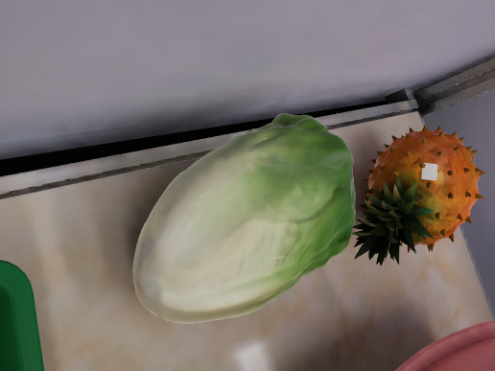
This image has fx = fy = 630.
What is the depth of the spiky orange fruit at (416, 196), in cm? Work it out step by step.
Real span ~ 8.8 cm
Edges: (369, 187), (471, 208)
Apparent span = sqrt((471 - 369)**2 + (208 - 187)**2) = 104 px
Distance = focal length * real span / apparent span = 630 * 8.8 / 104 = 53.3 cm
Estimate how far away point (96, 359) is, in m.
0.383
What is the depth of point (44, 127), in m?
0.402
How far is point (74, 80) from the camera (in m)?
0.323
